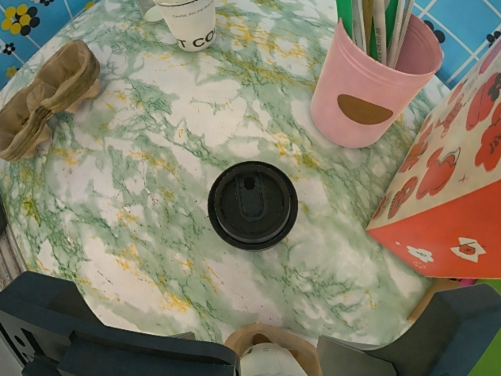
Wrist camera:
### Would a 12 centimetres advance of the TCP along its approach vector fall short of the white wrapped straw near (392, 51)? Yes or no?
Yes.

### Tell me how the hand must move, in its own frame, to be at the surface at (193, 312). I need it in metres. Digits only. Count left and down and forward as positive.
0.079, 0.091, 0.118

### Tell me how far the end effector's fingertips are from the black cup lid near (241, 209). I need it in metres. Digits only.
0.128

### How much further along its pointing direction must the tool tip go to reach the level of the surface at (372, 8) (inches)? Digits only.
5.5

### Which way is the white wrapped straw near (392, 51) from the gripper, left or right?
right

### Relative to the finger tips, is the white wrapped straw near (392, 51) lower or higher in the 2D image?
Higher.

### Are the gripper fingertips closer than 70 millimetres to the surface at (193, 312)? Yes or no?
No.

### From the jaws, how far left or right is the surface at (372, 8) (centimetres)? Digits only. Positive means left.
-10.9

